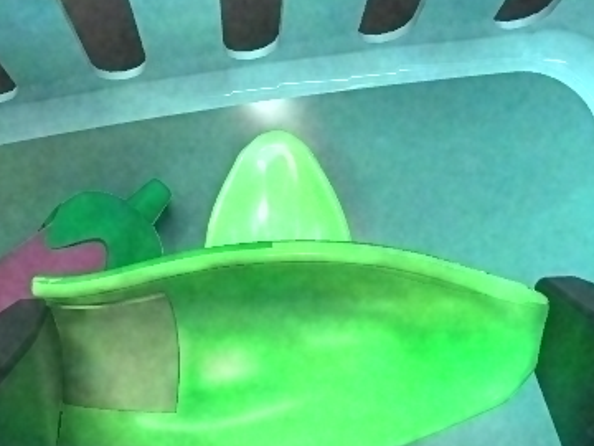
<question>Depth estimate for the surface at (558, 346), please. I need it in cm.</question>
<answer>10.6 cm</answer>
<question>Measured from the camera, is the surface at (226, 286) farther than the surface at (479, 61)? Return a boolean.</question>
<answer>false</answer>
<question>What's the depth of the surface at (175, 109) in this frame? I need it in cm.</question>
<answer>22.6 cm</answer>
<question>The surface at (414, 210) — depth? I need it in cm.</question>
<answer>23.0 cm</answer>
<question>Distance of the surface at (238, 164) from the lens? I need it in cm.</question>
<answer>21.9 cm</answer>
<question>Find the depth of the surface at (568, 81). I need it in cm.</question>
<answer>23.4 cm</answer>
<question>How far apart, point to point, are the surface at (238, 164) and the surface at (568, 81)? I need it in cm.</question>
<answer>8.0 cm</answer>
